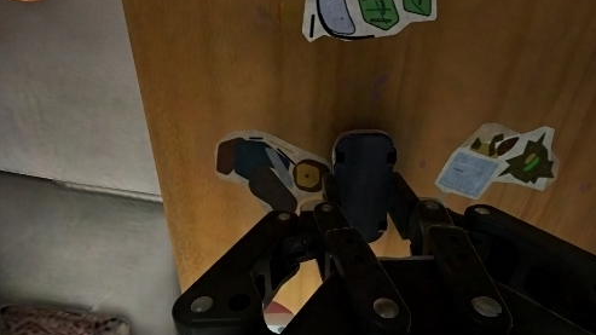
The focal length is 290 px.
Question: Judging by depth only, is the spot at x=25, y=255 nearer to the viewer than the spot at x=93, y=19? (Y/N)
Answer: N

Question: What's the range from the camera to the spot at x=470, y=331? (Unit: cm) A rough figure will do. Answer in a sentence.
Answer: Seen from the camera, the spot at x=470, y=331 lies at a depth of 6 cm.

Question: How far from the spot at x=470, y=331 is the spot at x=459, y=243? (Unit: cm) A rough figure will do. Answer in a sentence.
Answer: The distance separating the spot at x=459, y=243 and the spot at x=470, y=331 is roughly 3 cm.

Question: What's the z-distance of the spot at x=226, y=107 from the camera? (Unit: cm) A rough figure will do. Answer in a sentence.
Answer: The spot at x=226, y=107 appears at a camera distance of 16 cm.

